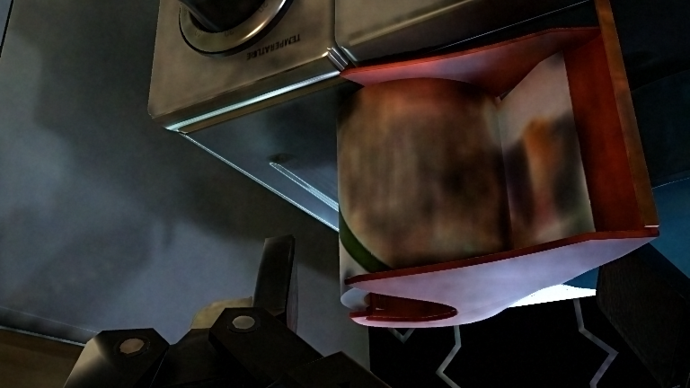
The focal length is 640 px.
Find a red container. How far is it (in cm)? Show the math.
Location: (521, 212)
Endpoints: (338, 216), (638, 132)
Apparent size = √((638 − 338)² + (216 − 132)²) = 312 px
True size ≈ 7.6 cm
Distance = focal length × true size ÷ apparent size = 640 × 7.6 ÷ 312 = 15.6 cm
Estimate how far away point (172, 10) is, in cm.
21.2
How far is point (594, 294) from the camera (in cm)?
40.7
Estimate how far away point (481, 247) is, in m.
0.153
